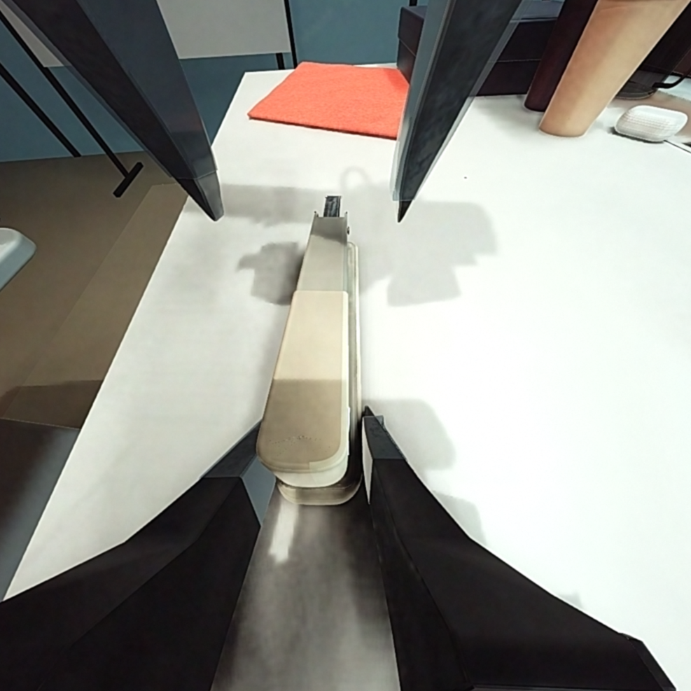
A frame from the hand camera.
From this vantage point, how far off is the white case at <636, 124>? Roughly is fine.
25 centimetres
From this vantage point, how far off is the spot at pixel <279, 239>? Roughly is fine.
18 centimetres
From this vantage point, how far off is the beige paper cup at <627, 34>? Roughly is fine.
20 centimetres
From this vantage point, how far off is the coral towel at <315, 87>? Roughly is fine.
38 centimetres
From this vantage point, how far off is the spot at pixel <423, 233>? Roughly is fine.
18 centimetres
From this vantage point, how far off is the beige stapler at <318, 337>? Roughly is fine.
8 centimetres
